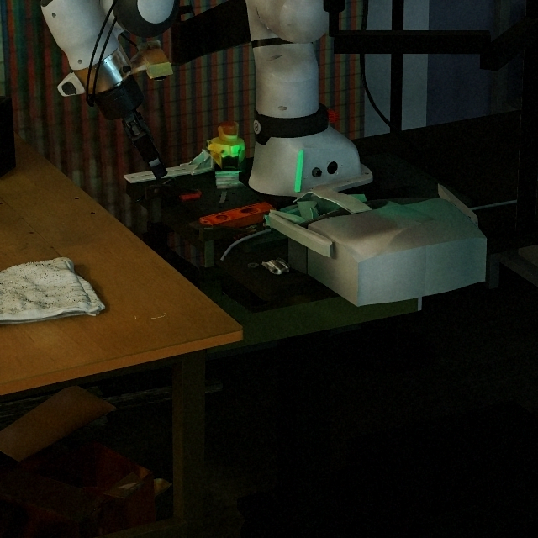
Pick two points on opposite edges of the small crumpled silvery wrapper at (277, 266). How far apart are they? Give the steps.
Real size ≈ 3.6 cm
Opposite edges: (268, 269), (288, 263)
Size in pixels = √((288 − 268)² + (269 − 263)²) = 21 px
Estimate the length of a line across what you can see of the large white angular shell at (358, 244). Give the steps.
Real size ≈ 32.8 cm
Opposite edges: (288, 245), (486, 244)
Size in pixels = √((486 − 288)² + (245 − 244)²) = 198 px
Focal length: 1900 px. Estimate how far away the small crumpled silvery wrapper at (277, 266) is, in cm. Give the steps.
Depth = focal length × real size / size in pixels = 1900 × 3.6 / 21 = 325.7 cm
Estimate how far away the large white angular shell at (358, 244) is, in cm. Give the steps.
Depth = focal length × real size / size in pixels = 1900 × 32.8 / 198 = 314.7 cm
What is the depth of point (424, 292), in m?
3.062
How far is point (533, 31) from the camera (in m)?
3.127
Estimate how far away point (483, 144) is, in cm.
375.2
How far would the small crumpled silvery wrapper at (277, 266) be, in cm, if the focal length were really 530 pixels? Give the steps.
Depth = focal length × real size / size in pixels = 530 × 3.6 / 21 = 90.9 cm
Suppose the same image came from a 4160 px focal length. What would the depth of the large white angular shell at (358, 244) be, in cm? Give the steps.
Depth = focal length × real size / size in pixels = 4160 × 32.8 / 198 = 689.1 cm
